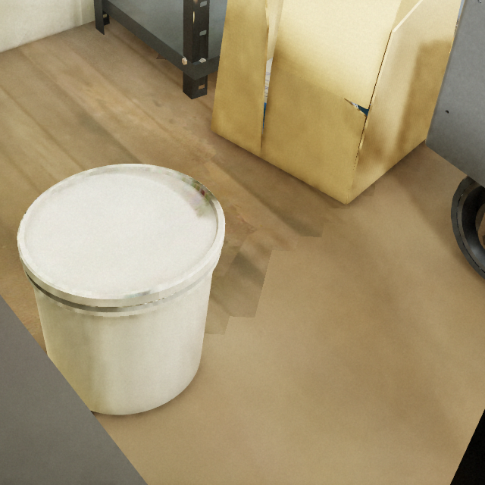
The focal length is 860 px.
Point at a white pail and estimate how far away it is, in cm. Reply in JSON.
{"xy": [153, 251], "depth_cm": 85.4}
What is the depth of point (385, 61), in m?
1.041
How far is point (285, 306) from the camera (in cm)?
108.0
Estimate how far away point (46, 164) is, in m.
1.278
